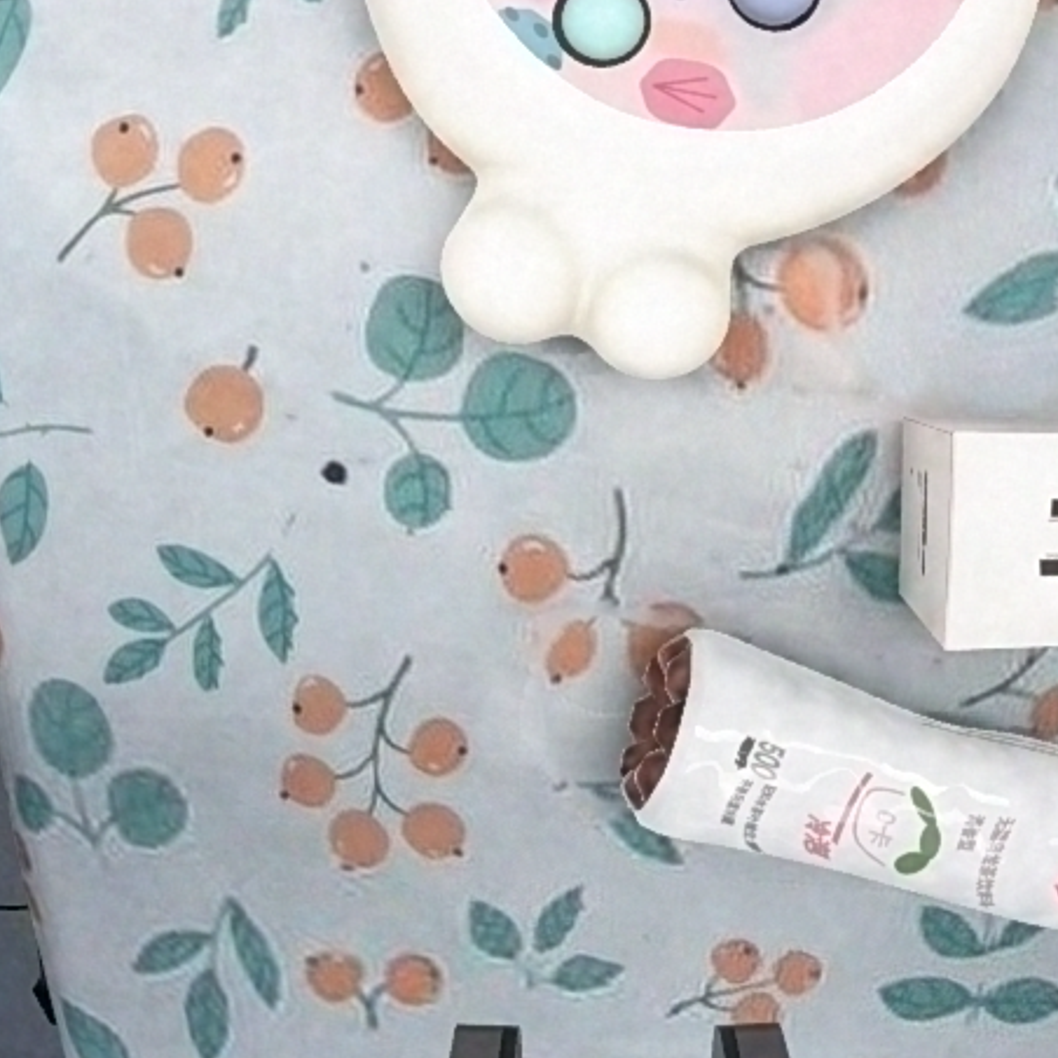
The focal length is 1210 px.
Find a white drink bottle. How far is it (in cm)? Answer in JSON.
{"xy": [935, 818], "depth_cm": 34.3}
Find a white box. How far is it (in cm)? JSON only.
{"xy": [1038, 518], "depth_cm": 31.3}
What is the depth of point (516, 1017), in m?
0.433
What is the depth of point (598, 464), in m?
0.366
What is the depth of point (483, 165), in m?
0.306
